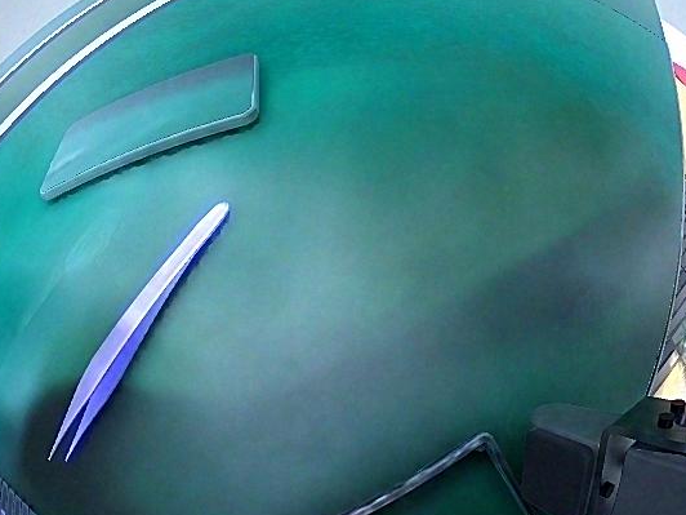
the purple tweezers seen at (x=127, y=333) depth	4.0 in.
distance camera to point (x=231, y=484)	3.3 in.
point (x=232, y=505) depth value	3.2 in.
point (x=289, y=382) camera range	3.9 in.
point (x=549, y=447) to the purple tweezers seen at (x=127, y=333) dist	5.2 in.
point (x=381, y=498) distance from viewpoint	2.9 in.
point (x=549, y=447)/point (x=384, y=393) closer to camera	Point (x=549, y=447).
